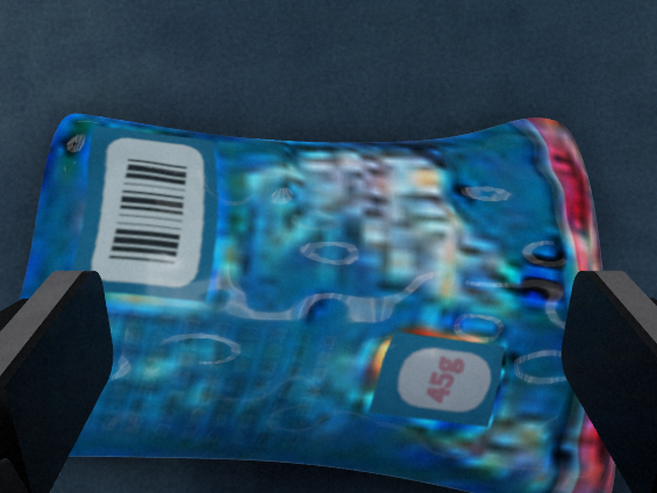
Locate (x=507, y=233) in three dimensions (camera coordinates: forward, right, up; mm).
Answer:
(188, 52, 4)

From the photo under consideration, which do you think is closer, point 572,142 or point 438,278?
point 438,278

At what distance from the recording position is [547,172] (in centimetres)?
19.8

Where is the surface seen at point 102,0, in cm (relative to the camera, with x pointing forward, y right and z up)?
(23.6, -8.1, 8.9)

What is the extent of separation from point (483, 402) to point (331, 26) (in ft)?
0.46

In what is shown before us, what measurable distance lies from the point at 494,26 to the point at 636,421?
17.5 cm

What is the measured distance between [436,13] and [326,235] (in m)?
0.10

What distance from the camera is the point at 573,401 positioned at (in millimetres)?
182

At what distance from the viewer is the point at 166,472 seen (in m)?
0.21

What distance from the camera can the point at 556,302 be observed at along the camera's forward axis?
0.18 m

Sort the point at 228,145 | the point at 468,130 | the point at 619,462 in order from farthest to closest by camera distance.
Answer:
the point at 468,130
the point at 228,145
the point at 619,462

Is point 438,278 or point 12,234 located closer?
point 438,278

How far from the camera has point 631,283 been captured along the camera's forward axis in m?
0.11

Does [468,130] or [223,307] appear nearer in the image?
[223,307]

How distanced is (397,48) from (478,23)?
3.1cm

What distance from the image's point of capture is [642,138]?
0.737 feet

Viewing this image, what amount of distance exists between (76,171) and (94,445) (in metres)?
0.08

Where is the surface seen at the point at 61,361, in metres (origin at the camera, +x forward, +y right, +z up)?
(0.098, -0.041, -0.018)

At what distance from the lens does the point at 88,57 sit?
0.23 m

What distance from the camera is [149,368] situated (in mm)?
184

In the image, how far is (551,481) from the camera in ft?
0.61

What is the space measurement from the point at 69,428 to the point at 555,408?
0.437 ft

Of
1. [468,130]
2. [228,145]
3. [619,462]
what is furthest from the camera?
[468,130]
